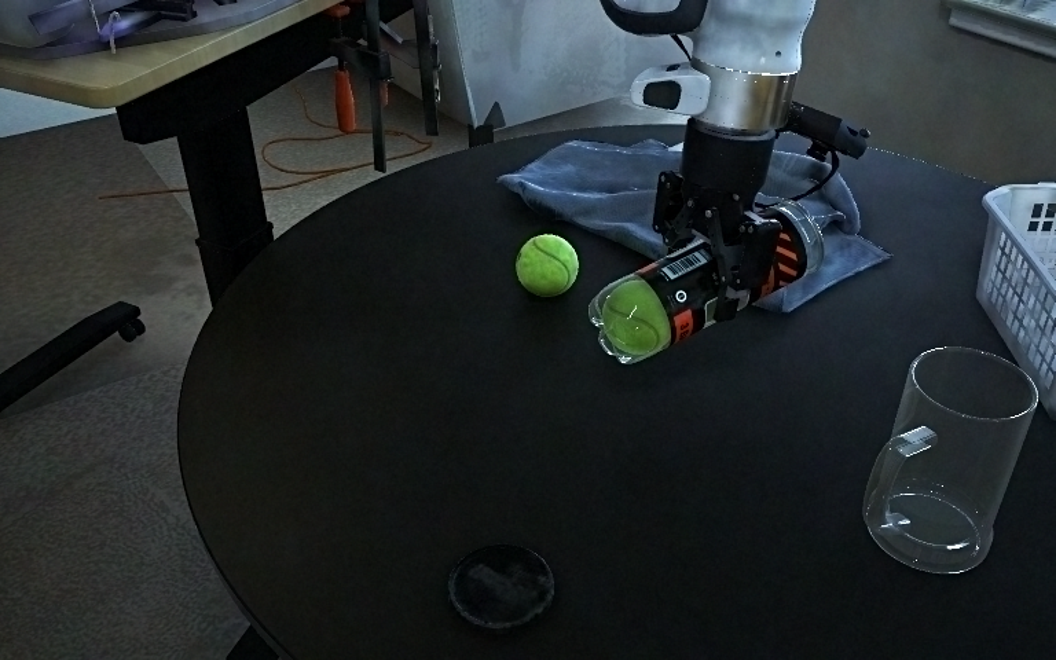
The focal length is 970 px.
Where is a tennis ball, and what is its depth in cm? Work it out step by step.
Position in the image: (557, 259)
Edges: (515, 266), (578, 266)
Span in the image = 578 - 515 = 63 px
Real span ≈ 6.6 cm
Distance from the camera = focal length · real span / span in the image = 970 · 6.6 / 63 = 101.6 cm
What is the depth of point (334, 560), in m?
0.753
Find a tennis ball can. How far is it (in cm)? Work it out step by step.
Position in the image: (671, 312)
Edges: (642, 268), (678, 342)
Span in the image = √((678 - 642)² + (342 - 268)²) = 82 px
Real span ≈ 7.3 cm
Distance from the camera = focal length · real span / span in the image = 970 · 7.3 / 82 = 86.4 cm
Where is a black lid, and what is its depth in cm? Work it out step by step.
Position in the image: (501, 600)
Edges: (448, 589), (554, 589)
Span in the image = 554 - 448 = 106 px
Real span ≈ 7.8 cm
Distance from the camera = focal length · real span / span in the image = 970 · 7.8 / 106 = 71.4 cm
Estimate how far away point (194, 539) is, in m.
1.782
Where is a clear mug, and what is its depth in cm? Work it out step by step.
Position in the image: (923, 461)
Edges: (911, 567), (983, 351)
Span in the image = √((983 - 911)² + (567 - 351)²) = 228 px
Real span ≈ 17.1 cm
Distance from the camera = focal length · real span / span in the image = 970 · 17.1 / 228 = 72.8 cm
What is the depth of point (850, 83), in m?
1.760
